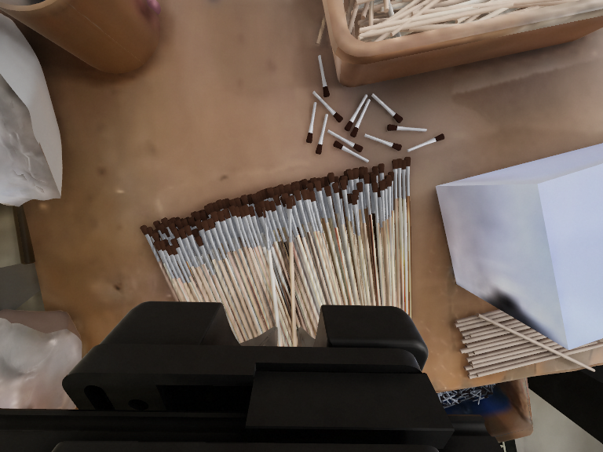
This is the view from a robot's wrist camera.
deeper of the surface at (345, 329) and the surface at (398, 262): The surface at (398, 262)
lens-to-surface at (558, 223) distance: 13.8 centimetres
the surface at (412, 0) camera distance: 20.0 centimetres
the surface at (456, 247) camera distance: 22.6 centimetres
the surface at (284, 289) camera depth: 21.5 centimetres
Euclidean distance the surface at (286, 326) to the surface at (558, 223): 21.7 centimetres
